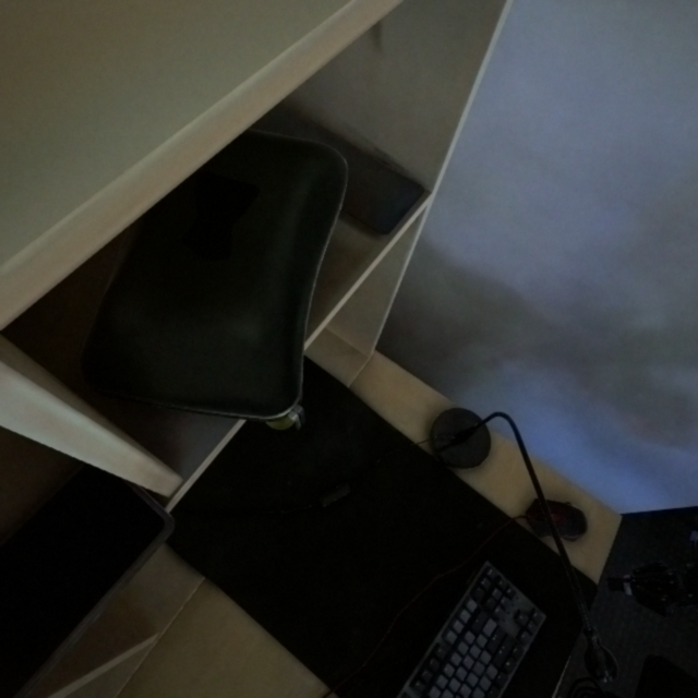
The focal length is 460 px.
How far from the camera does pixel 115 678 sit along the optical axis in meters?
0.679

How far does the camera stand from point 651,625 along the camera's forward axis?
4.988 feet

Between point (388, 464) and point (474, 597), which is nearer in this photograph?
point (474, 597)

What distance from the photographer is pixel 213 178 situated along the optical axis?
33.1 cm

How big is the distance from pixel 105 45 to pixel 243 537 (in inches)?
29.94

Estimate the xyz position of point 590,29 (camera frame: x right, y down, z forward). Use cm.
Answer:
(32.3, -42.6, 61.4)

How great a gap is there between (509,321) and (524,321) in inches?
1.55

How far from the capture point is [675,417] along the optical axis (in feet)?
3.532

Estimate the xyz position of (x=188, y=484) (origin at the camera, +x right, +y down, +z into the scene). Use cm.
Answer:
(-12.6, 10.7, 36.1)

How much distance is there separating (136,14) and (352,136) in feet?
1.264

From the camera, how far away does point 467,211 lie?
3.190ft

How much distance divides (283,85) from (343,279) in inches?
11.16

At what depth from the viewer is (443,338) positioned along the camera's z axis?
1.406 m

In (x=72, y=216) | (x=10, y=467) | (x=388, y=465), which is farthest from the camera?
(x=388, y=465)

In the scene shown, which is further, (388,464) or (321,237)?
(388,464)

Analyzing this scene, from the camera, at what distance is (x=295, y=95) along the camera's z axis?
517 millimetres

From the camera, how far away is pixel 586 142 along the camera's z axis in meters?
0.727
